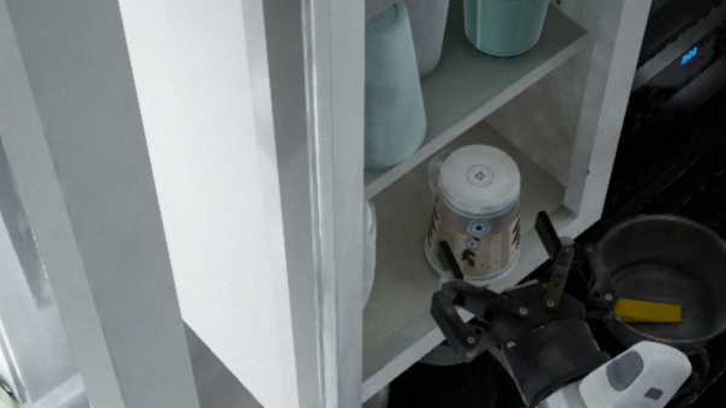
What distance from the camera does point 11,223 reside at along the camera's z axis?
1.216 meters

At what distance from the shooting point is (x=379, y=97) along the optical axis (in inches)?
39.77

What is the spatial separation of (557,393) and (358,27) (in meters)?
0.394

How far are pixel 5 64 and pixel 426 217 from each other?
92.2cm

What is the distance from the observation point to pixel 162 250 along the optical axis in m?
0.548

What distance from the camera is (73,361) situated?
4.733 feet

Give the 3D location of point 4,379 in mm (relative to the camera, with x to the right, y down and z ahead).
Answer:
(-380, 186, 1439)

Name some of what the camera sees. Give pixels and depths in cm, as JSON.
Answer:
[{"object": "yellow block", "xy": [648, 311], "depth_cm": 178.0}, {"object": "stove grate", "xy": [723, 129], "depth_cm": 197.5}]

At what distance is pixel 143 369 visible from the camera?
0.565 metres

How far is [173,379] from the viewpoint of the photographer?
0.610 metres

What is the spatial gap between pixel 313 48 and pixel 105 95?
0.288 meters

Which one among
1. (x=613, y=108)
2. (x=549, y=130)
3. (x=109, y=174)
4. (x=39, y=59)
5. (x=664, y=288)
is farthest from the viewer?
(x=664, y=288)

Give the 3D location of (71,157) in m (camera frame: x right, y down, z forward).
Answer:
(-0.094, -0.015, 0.436)

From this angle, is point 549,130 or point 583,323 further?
point 549,130

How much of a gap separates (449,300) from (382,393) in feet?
1.676

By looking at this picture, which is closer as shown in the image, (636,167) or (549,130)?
(549,130)

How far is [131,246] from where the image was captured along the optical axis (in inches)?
20.15

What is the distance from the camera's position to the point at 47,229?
0.462m
